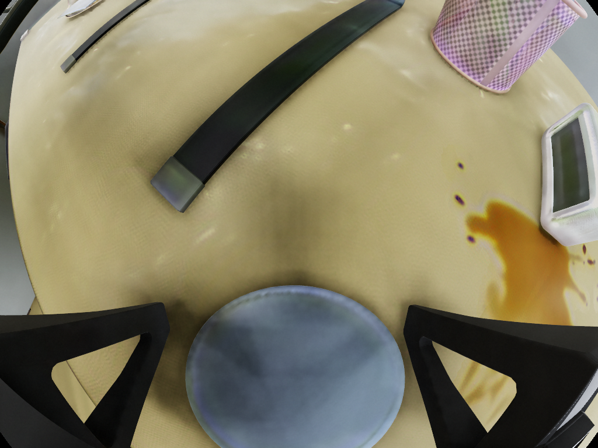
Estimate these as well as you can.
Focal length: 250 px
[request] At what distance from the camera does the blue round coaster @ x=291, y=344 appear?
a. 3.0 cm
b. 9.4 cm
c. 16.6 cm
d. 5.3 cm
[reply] b
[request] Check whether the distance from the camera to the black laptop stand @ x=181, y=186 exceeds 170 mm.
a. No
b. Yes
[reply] a
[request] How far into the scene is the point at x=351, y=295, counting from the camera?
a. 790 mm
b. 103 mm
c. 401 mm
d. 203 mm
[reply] b
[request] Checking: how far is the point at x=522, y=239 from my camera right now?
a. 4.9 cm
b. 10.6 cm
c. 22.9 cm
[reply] b
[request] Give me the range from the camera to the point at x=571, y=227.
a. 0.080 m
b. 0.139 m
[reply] a
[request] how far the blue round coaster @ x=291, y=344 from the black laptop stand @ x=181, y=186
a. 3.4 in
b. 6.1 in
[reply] a
